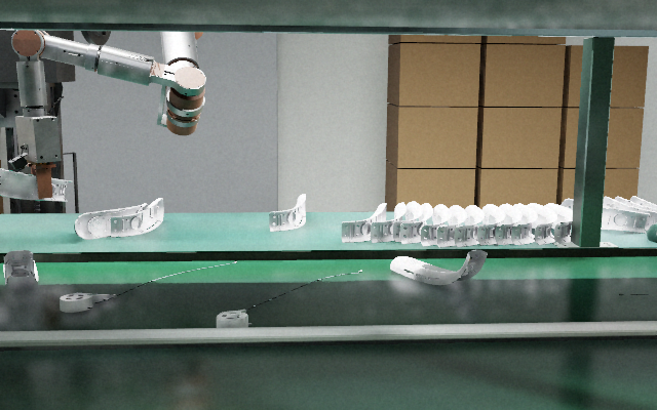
Measured point to point, the spot at column 591, row 87 and the white curved shell near column 23, row 259 are 1.030 metres apart.
From the spot at column 287, row 343 to the spot at column 416, row 390 it is 0.222 metres.
The segment joining the spot at column 187, row 278 and the spot at column 113, row 365 has a length of 0.388 metres.
